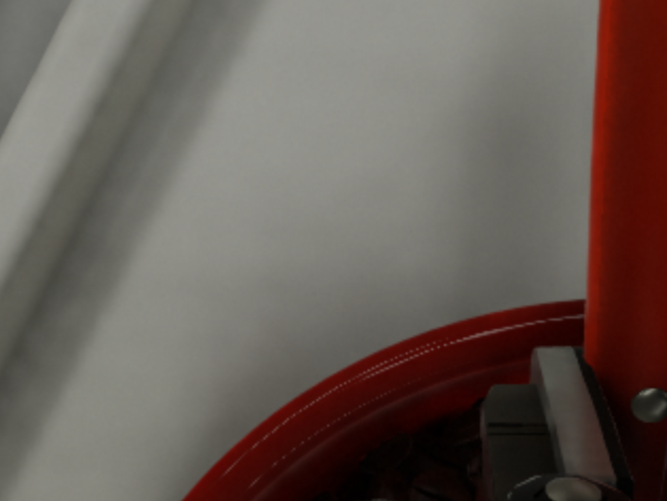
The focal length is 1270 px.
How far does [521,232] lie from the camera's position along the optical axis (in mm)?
237

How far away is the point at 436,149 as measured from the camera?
0.774 ft

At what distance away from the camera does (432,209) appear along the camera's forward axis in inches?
9.35

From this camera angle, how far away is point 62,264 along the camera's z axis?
0.24 meters

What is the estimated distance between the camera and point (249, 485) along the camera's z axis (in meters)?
0.19

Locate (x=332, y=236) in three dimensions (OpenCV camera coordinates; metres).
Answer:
(0.000, -0.003, 0.239)

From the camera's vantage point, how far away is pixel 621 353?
0.15 m

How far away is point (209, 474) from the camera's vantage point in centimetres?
18.8

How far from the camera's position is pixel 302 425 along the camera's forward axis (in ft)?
0.61

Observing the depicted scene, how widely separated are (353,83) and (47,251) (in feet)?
0.21

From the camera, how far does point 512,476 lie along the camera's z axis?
139mm

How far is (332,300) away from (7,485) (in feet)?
0.24

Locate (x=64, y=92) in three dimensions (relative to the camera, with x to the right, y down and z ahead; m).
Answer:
(-0.045, -0.027, 0.211)

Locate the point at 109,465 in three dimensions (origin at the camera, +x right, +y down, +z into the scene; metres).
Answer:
(-0.043, 0.041, 0.249)
